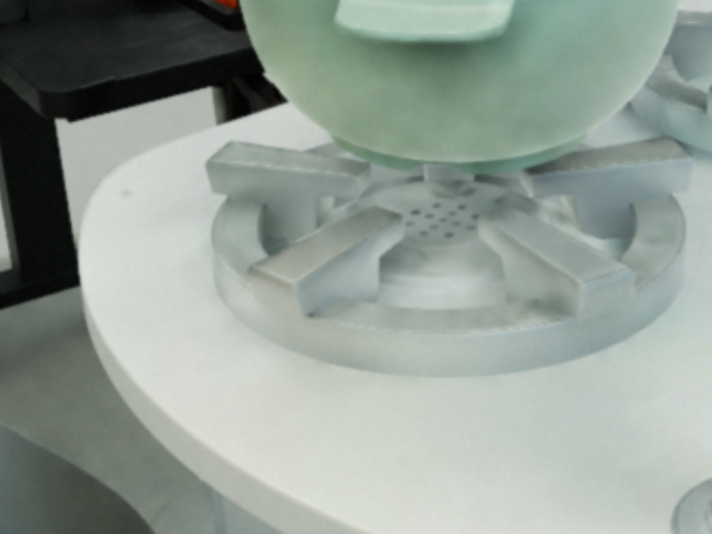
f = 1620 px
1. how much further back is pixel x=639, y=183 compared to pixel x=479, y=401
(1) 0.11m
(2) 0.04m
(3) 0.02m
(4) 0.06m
4
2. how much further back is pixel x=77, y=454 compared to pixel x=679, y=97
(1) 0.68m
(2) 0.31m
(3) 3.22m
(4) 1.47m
4
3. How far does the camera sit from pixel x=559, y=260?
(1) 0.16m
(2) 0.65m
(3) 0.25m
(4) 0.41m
4
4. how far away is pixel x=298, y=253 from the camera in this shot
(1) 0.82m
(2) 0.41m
2
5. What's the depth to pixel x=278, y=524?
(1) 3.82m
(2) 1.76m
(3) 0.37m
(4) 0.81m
3
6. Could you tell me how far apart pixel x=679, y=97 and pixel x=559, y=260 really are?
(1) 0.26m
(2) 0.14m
2
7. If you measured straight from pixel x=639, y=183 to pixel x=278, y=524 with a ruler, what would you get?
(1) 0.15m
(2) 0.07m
1
